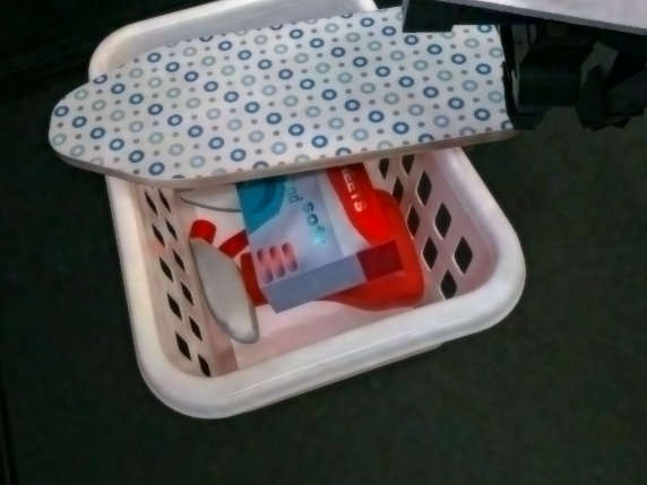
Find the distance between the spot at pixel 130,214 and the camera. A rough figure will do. 36 centimeters
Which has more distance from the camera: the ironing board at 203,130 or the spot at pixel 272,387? the ironing board at 203,130
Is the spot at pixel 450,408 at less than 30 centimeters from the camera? no
